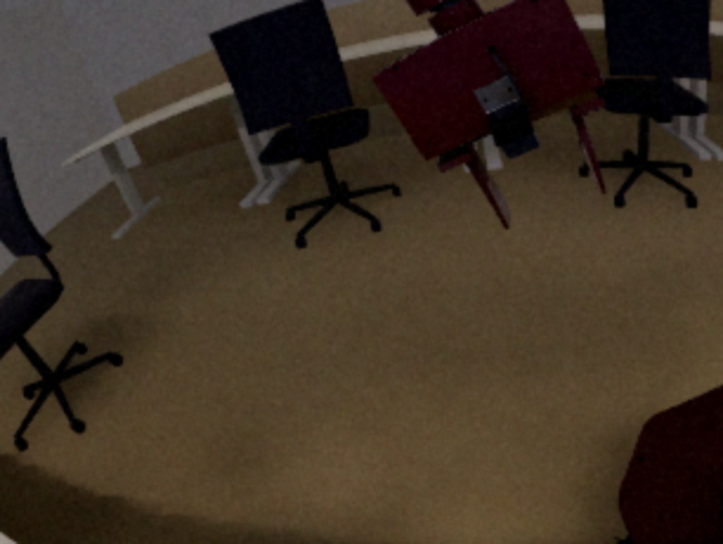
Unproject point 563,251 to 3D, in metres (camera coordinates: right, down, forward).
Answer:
(0.740, -0.085, 1.471)

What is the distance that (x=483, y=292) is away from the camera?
4.594 ft

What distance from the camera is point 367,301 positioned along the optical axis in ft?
4.975

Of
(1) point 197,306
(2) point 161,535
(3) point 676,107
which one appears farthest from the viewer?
(1) point 197,306

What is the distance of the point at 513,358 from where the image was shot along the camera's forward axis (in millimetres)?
1132

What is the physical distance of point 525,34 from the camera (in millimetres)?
234

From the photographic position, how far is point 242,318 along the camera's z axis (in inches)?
64.26

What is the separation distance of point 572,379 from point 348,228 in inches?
50.29

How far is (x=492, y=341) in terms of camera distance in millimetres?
1205

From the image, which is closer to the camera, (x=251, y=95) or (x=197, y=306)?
(x=251, y=95)

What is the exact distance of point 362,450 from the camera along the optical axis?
1010 mm

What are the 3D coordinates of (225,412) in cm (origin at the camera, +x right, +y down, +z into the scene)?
(-41.9, 42.6, 123.0)

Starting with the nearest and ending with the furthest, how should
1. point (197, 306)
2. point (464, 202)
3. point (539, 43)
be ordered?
1. point (539, 43)
2. point (197, 306)
3. point (464, 202)

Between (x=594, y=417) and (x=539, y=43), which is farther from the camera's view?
(x=594, y=417)

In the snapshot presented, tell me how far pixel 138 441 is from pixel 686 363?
1677 mm

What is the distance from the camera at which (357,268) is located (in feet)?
5.616

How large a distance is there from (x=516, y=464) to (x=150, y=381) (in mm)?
1286

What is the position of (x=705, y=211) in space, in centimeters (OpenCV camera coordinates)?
(148.6, -30.0, 145.4)

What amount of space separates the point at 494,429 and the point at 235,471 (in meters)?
0.688

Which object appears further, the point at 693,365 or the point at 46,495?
the point at 46,495

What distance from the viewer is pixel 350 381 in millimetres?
1217

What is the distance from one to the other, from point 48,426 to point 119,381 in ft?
1.292

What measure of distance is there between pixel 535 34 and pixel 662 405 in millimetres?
1013
